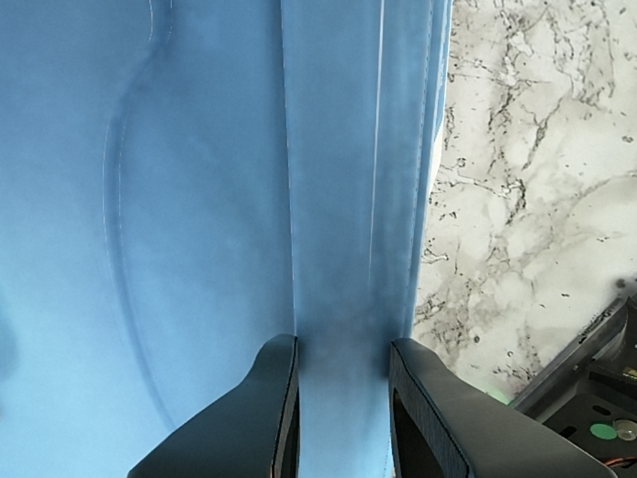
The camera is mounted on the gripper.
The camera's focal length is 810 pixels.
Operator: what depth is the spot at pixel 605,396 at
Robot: roughly 46.6 cm
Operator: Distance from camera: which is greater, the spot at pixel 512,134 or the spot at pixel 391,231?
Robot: the spot at pixel 512,134
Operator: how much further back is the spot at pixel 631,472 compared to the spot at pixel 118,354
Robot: roughly 30.4 cm
